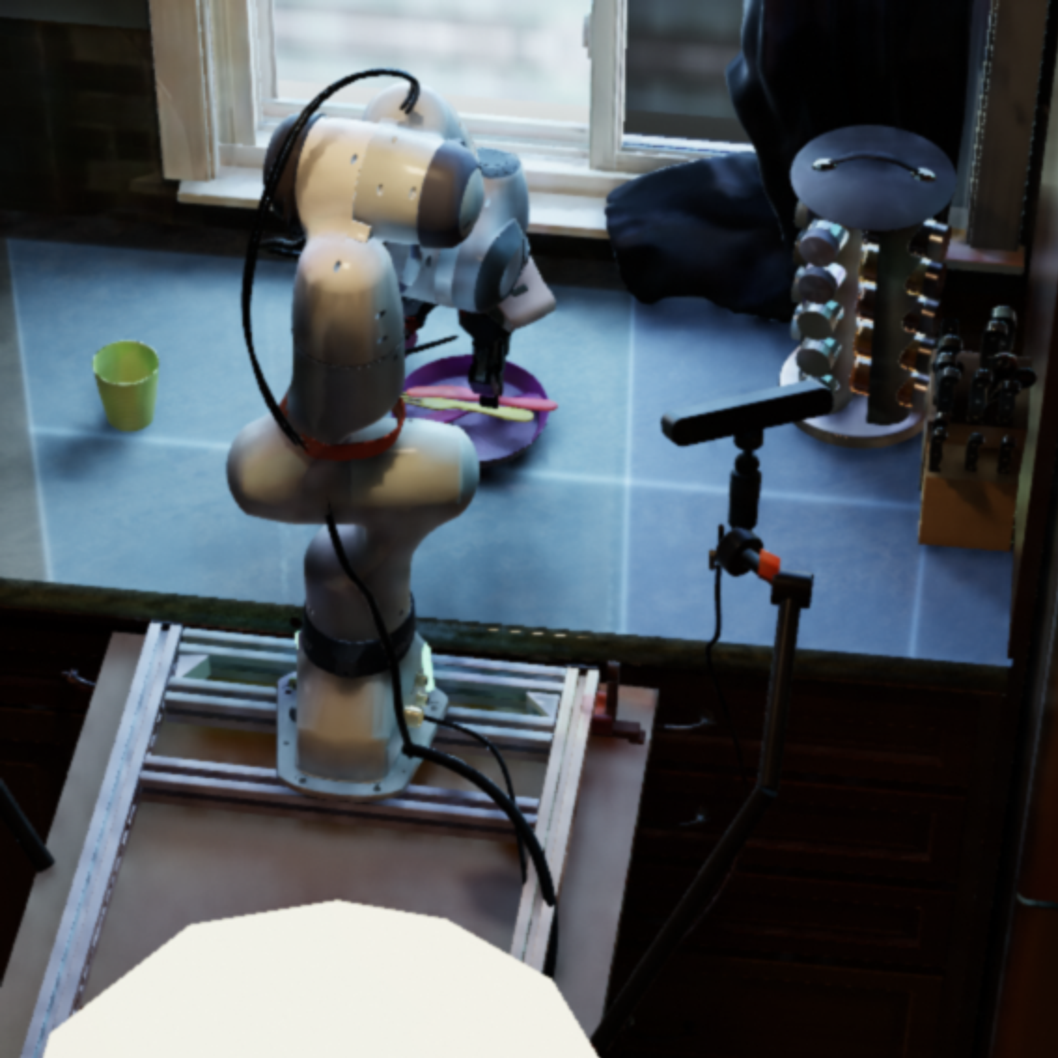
narrower than 0.03 metres, the lime green cup located at <127, 392>?
Answer: No
From end to end, how long is the lime green cup located at <127, 392>? Roughly is fine.
Answer: 0.1 metres
